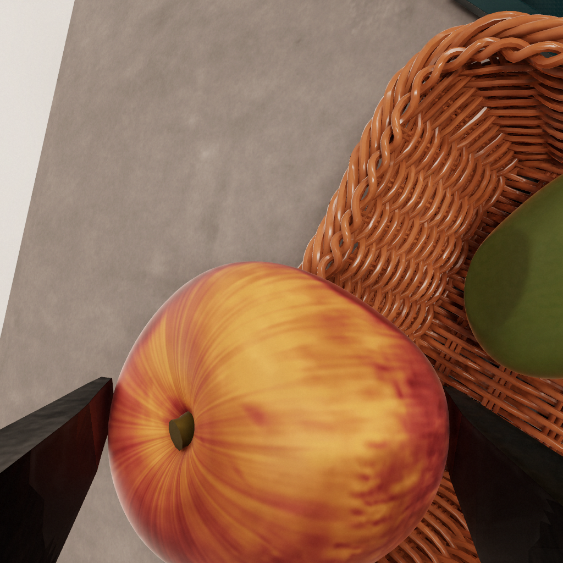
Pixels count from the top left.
Prompt: Is point (559, 200) located more distant from the camera compared to point (418, 377)?
Response: yes

Prompt: Under 7 centimeters from the camera, point (217, 384)?
Response: no

Prompt: How far away does point (60, 14) sit from the point where this was shot in cm? Round it. Digits only.
Response: 48

Prompt: How far is point (551, 257) from where the picture was taken in cm? Round it. Digits only.
Response: 15

